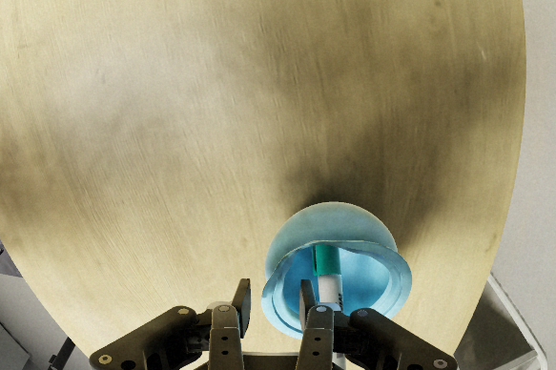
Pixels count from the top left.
Is the spot at pixel x=66, y=169 leftwards compared to the claw?
(A) Yes
(B) No
Answer:
(A)
Say how the jaws should travel, in their own frame, to arrive at the spot at pixel x=261, y=228.
(A) left by 1.3 centimeters / down by 2.4 centimeters / forward by 7.2 centimeters
(B) left by 1.3 centimeters / up by 2.4 centimeters / forward by 7.2 centimeters
Answer:
(B)
How far does the spot at pixel x=138, y=140 sit from the gripper fingertips?
(A) 27.8 centimeters
(B) 15.5 centimeters
(C) 50.1 centimeters
(D) 90.0 centimeters
Answer:
(B)
How much reach is still needed along the approach axis to get level with the spot at pixel x=66, y=169?
(A) 1.6 centimeters
(B) 5.5 centimeters
(C) 10.0 centimeters
(D) 3.0 centimeters
Answer:
(B)
